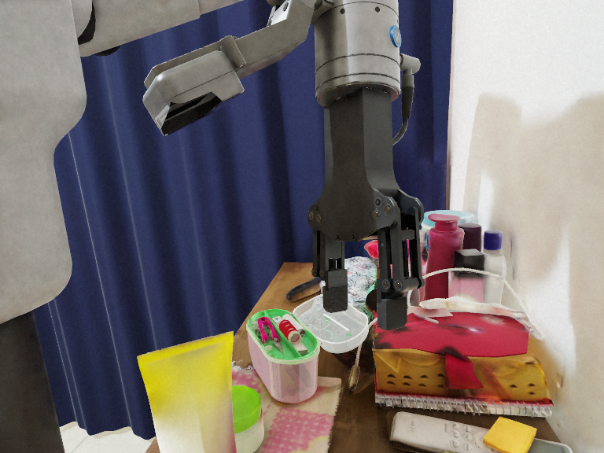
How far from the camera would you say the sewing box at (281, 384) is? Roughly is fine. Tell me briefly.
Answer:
Around 19 inches.
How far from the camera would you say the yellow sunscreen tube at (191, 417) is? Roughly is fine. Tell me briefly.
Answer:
Around 12 inches.
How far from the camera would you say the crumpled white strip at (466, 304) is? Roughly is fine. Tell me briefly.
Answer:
Around 22 inches.
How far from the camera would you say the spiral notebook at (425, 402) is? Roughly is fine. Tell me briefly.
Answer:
Around 18 inches.
